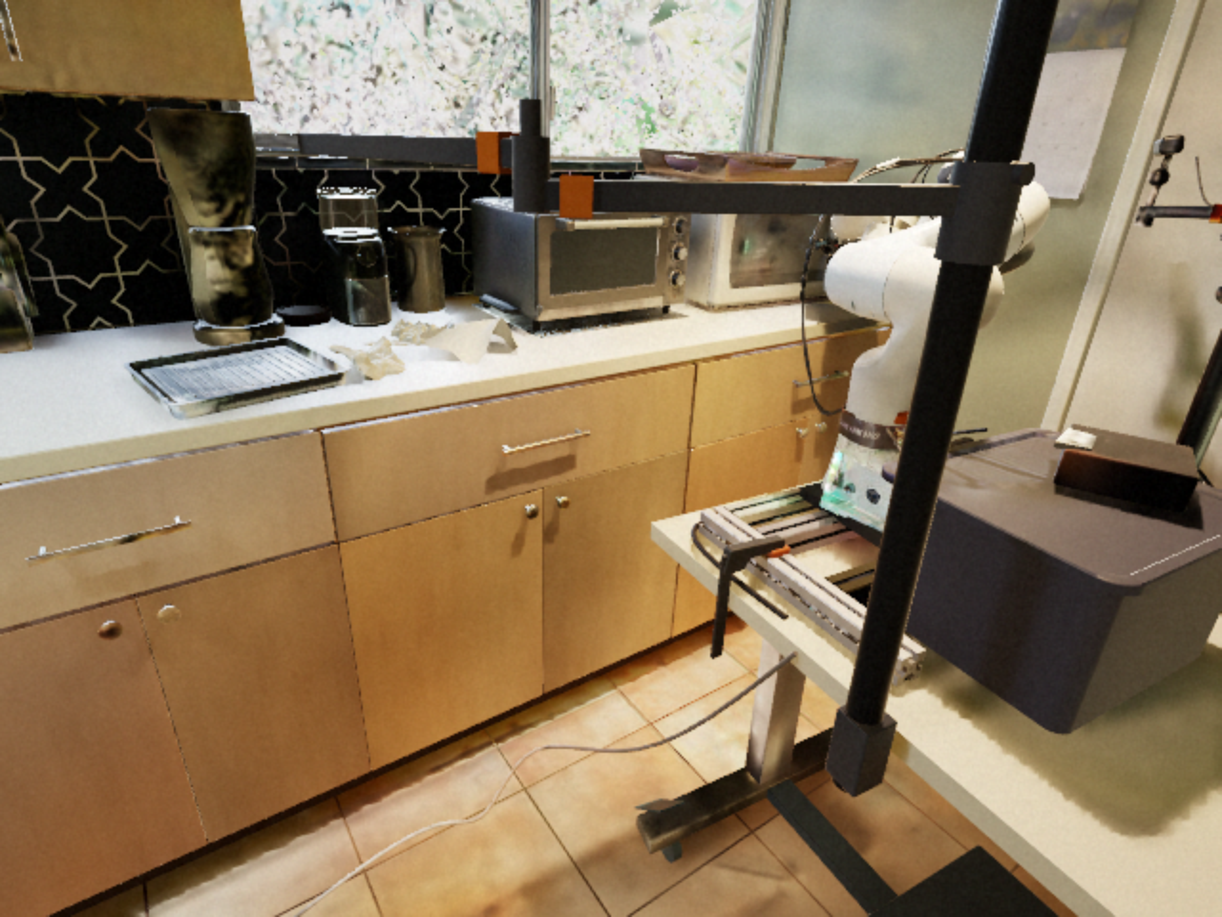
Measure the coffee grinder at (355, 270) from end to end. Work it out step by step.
True size ≈ 29.7 cm
Edge pixels: (348, 187), (360, 326)
Size in the image = √((360 - 348)² + (326 - 187)²) = 140 px
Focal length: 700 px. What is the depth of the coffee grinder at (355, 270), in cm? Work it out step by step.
Distance = focal length · true size / size in the image = 700 · 29.7 / 140 = 148.5 cm
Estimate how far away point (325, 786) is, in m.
1.409
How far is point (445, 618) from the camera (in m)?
1.425
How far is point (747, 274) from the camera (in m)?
1.773
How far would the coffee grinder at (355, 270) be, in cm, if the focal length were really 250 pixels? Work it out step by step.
Distance = focal length · true size / size in the image = 250 · 29.7 / 140 = 53.0 cm
